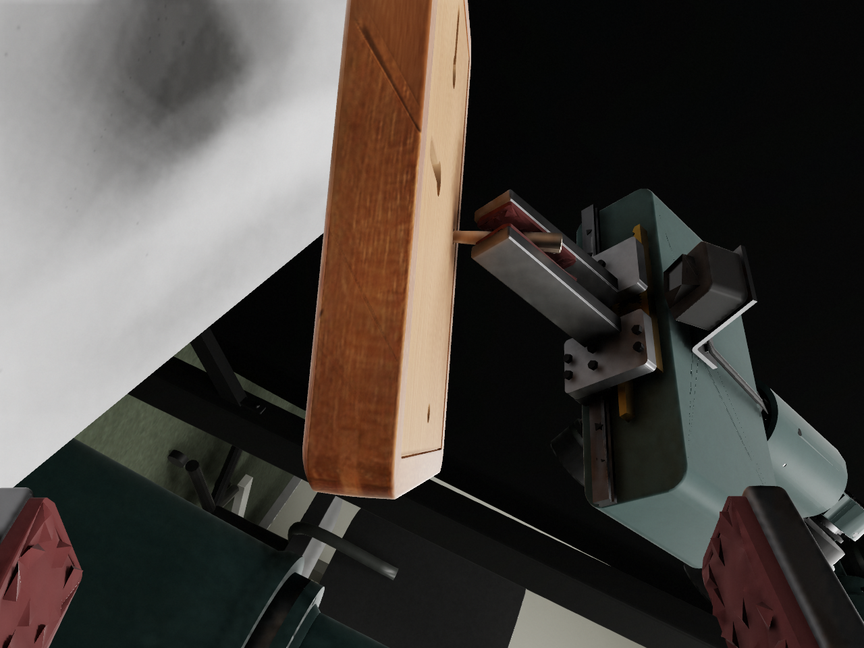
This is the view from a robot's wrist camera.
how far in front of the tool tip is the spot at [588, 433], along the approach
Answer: 142 millimetres.
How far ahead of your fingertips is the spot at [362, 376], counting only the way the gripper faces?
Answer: 55 millimetres more.
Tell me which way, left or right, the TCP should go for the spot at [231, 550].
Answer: Pretty sure it's left.
